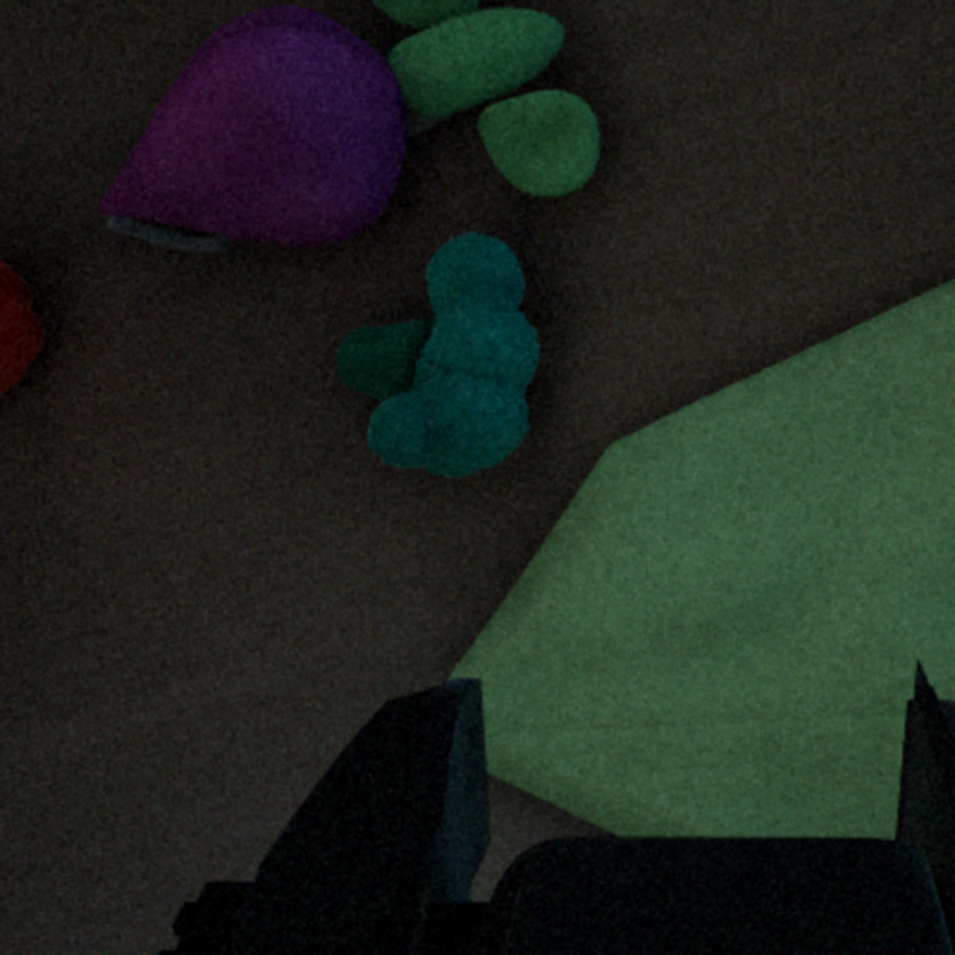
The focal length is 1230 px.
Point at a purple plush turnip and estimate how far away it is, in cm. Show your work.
Position in the image: (285, 163)
Endpoints: (326, 17), (337, 240)
Size in the image = √((337 − 326)² + (240 − 17)²) = 223 px
Physical size ≈ 5.1 cm
Distance = focal length × physical size ÷ size in the image = 1230 × 5.1 ÷ 223 = 28.1 cm
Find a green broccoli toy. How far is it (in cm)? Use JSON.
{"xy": [473, 421], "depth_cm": 27.8}
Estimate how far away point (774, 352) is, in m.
0.307
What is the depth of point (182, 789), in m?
0.314
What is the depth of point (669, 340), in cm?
31.0
